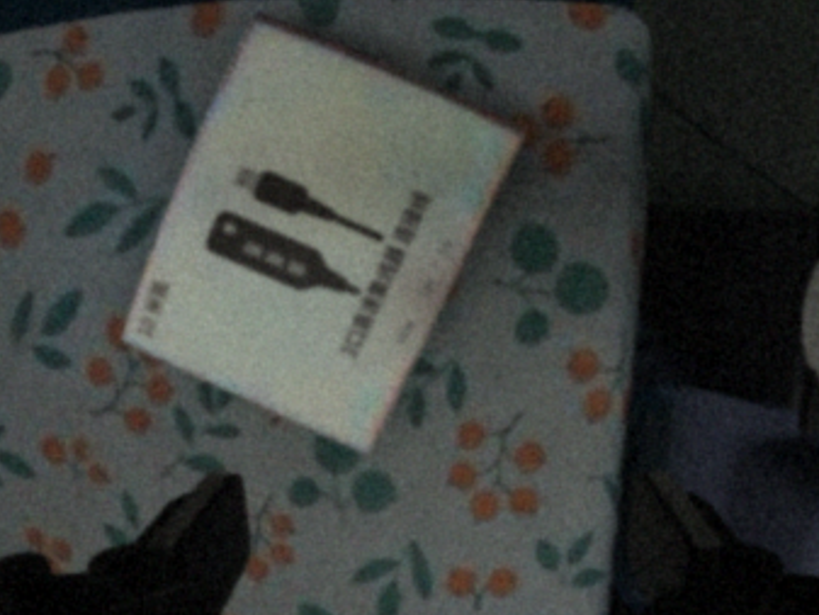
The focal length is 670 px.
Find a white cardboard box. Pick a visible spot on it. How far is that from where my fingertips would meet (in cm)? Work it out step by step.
Where the fingertips would meet: pixel (438, 504), depth ≈ 14.9 cm
White cardboard box: pixel (290, 210), depth ≈ 35.4 cm
Ahead = object depth - fingertip depth = 35.4 - 14.9 = 20.5 cm
Right of the fingertips ≈ -7.8 cm
Down from the fingertips ≈ -11.9 cm
Total distance = √(ahead² + right² + down²) = √(20.5² + (-7.8)² + (-11.9)²) = 25.0 cm
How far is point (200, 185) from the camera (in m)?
0.350
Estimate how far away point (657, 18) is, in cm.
103.4
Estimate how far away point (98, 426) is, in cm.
43.5
